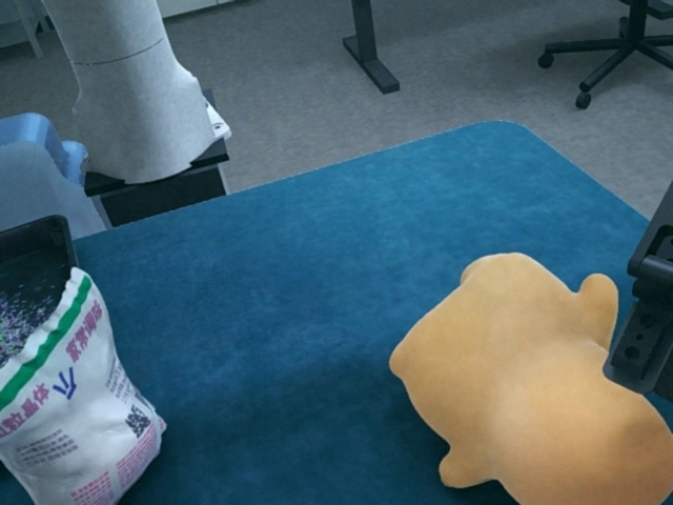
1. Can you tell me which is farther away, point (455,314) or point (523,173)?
point (523,173)
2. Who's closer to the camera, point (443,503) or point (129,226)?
point (443,503)
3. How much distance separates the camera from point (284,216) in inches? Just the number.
27.5
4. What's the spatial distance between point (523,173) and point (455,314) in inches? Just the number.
12.7
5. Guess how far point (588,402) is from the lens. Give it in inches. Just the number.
13.5
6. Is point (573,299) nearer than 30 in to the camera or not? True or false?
True
